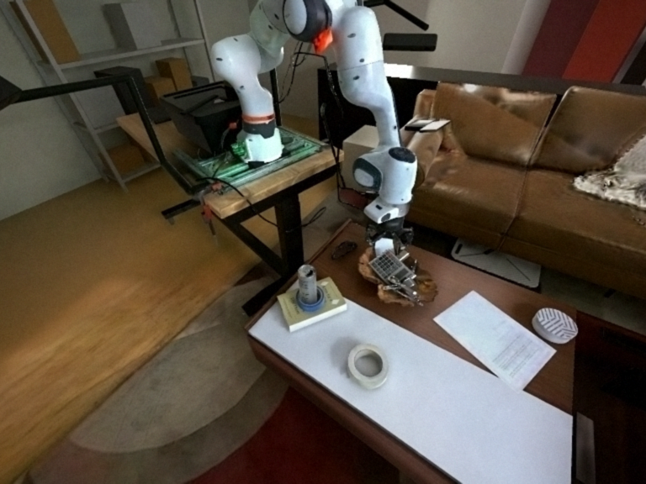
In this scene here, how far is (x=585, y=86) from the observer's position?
5.852ft

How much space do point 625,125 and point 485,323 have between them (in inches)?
53.29

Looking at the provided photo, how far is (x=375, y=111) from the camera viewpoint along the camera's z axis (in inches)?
30.44

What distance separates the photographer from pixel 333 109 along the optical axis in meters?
2.533

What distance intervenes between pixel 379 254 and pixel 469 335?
1.352ft

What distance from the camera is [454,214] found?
1.534 m

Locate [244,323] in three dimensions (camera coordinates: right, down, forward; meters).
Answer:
(-0.399, 0.413, 1.407)

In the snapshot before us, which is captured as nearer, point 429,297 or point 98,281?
point 429,297

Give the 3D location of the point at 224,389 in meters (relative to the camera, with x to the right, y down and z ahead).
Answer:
(-0.420, 0.623, 1.175)

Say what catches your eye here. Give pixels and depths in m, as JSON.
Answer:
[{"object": "wooden bowl", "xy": [385, 298], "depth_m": 0.967}, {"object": "whitish tape roll", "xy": [373, 352], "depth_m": 0.841}, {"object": "olive-green book", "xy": [294, 322], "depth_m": 0.912}, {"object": "calculator", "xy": [392, 267], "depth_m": 1.063}, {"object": "white paper sheet", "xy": [483, 332], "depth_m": 0.921}, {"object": "white board", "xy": [466, 439], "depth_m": 0.706}]

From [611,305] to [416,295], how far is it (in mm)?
1272

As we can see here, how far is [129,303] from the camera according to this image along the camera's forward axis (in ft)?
4.971

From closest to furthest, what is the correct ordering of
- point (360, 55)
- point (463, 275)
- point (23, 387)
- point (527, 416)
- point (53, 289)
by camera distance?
1. point (360, 55)
2. point (527, 416)
3. point (463, 275)
4. point (23, 387)
5. point (53, 289)

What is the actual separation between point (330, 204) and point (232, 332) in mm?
1200

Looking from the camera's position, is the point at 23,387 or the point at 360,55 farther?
the point at 23,387

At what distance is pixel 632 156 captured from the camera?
141.7cm

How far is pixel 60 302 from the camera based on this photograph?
1.528 metres

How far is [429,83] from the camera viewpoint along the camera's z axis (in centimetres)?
200.5
